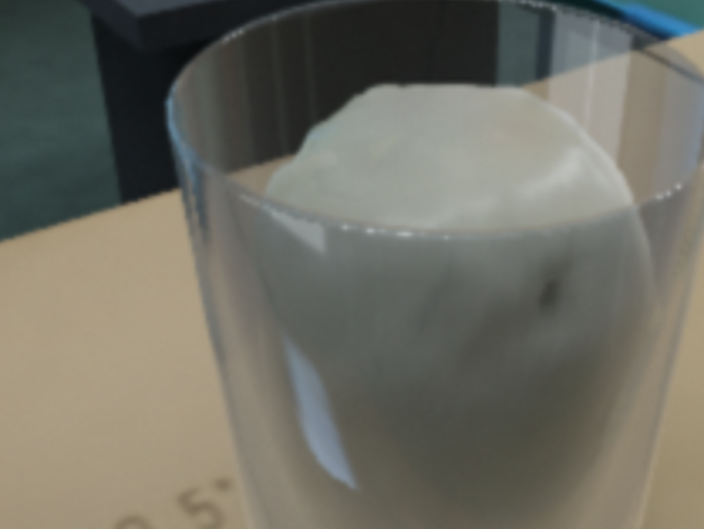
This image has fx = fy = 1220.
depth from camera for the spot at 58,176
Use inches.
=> about 74.5 in
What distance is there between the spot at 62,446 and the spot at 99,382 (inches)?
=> about 0.8 in
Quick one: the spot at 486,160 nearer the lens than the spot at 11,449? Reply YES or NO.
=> YES
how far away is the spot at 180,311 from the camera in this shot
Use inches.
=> about 11.1 in
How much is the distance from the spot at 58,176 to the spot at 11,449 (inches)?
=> about 66.7 in
